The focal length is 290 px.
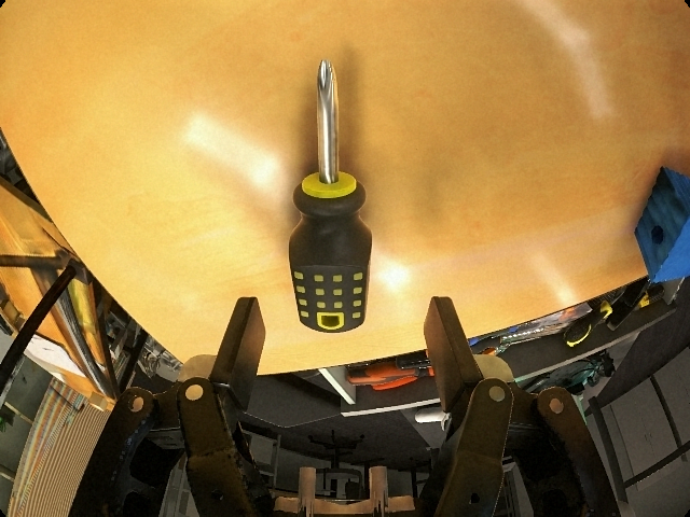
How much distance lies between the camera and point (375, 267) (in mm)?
133

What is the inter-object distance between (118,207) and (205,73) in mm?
80

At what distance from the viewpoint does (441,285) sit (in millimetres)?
141

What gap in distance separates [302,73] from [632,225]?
7.42 inches

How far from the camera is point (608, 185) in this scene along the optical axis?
100 millimetres

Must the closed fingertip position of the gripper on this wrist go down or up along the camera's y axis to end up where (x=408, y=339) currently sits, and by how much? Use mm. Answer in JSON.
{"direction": "down", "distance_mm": 32}

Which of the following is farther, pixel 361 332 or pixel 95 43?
pixel 361 332

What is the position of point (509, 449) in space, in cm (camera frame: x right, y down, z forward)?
(5.3, 6.2, 7.0)

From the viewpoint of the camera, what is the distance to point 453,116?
89 millimetres

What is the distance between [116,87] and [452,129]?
0.130 metres

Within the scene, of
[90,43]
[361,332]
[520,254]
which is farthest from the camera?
[361,332]

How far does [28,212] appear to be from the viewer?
0.281 m

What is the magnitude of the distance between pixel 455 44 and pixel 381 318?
0.133m

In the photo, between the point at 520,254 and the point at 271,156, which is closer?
the point at 271,156

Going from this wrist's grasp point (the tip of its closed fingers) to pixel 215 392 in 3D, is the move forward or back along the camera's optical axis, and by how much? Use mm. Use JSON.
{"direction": "back", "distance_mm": 46}

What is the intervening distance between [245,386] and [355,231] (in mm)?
62

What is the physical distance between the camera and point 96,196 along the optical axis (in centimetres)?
10.7

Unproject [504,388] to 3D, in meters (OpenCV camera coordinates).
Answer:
(0.043, 0.035, 0.066)

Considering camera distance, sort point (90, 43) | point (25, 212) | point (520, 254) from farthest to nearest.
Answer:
point (25, 212) > point (520, 254) > point (90, 43)

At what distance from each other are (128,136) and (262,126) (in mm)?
60

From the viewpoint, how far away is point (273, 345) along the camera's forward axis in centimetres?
17.5

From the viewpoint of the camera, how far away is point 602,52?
6.3 cm

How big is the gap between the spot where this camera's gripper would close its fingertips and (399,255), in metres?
0.034

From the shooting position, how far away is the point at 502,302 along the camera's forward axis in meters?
0.149

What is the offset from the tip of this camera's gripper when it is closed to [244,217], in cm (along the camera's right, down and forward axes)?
(-4.2, -3.4, 0.4)

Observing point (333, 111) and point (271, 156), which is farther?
point (271, 156)

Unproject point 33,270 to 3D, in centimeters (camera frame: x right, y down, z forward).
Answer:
(-65.1, 2.6, 36.6)
